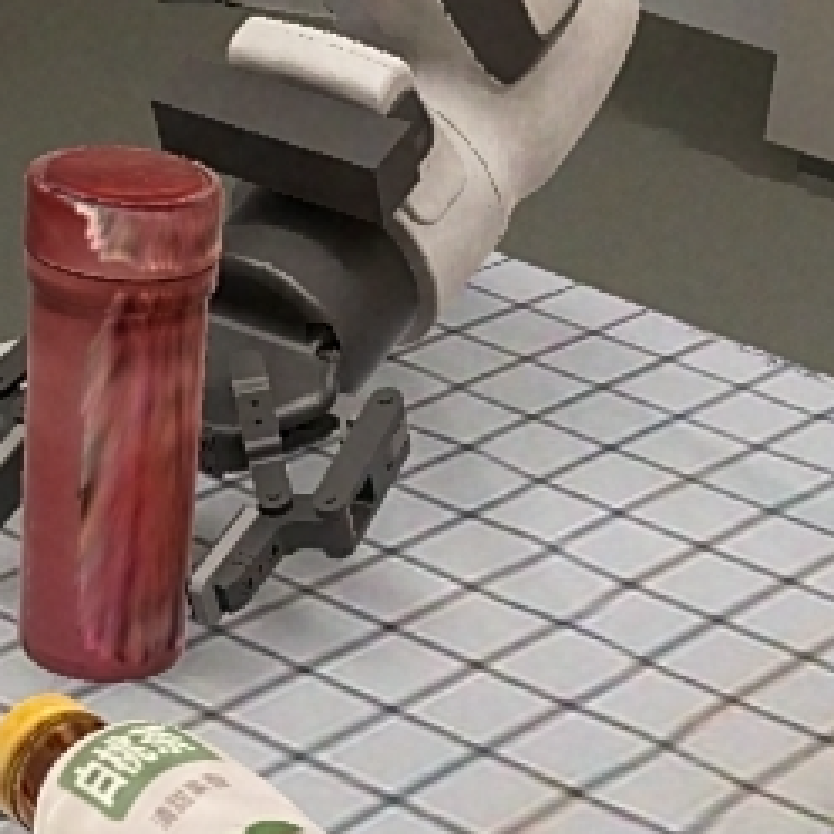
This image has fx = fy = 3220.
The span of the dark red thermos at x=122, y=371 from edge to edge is 6 centimetres.
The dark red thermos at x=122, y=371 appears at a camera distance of 102 centimetres.
